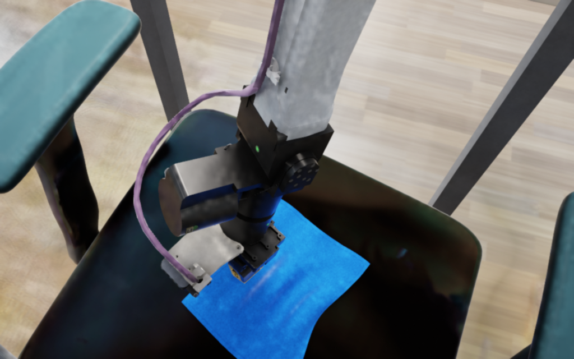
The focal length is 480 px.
Input: What distance is there between the surface at (518, 306) and the surface at (106, 171)? Report lengths in feet. Roughly is fine.
Output: approximately 4 feet
Input: Distance of the surface at (413, 63) from the lens? Report lengths in feet. Roughly is fine.
Output: approximately 5 feet
Input: So how far is the surface at (35, 50) from the surface at (205, 263)? Report lengths in feet. Roughly is fine.
Output: approximately 1 foot
Input: Which is more close to camera, the surface at (205, 263) or the surface at (9, 37)?
Output: the surface at (205, 263)
Input: Work out how far the surface at (9, 37) is from the surface at (413, 63). Report lengths in feet. Roughly is fine.
Output: approximately 4 feet
